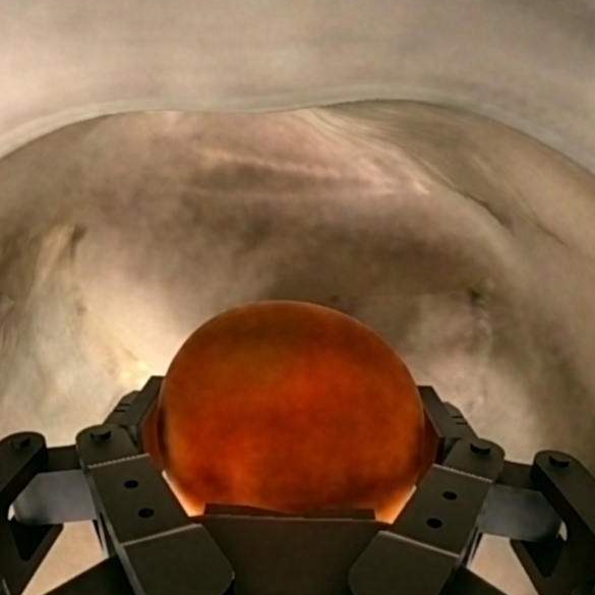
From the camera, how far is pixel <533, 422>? 14.0 cm
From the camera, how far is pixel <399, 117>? 6.9 cm
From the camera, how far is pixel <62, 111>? 3.1 cm
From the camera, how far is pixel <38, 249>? 13.4 cm
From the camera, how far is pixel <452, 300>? 16.0 cm
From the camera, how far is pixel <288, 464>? 9.9 cm
